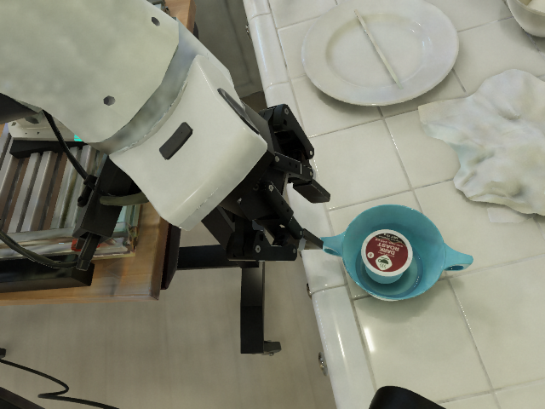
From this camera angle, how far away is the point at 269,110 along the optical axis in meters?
0.347

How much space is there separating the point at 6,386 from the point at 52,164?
1237mm

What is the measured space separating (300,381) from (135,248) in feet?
2.961

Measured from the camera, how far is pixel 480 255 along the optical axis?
1.438 feet

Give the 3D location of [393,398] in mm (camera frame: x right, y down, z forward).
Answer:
(37, 60, 125)

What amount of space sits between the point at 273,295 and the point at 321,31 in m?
0.995

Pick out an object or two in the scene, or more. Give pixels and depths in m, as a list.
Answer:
- stirrer (364, 27): 0.590 m
- coffee pod (392, 253): 0.403 m

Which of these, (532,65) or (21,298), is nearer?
(532,65)

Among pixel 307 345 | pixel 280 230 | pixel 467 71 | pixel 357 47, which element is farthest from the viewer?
pixel 307 345

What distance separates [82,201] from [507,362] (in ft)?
1.328

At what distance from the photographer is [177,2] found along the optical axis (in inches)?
31.82

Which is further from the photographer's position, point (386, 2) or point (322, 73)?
point (386, 2)

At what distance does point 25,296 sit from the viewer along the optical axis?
0.574 meters

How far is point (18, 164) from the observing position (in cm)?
67.5

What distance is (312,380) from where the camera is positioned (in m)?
1.271

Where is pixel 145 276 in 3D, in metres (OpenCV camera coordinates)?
(-0.173, 0.098, 0.552)

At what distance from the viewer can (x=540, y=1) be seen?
55.9 centimetres

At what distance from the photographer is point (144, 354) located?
4.621ft
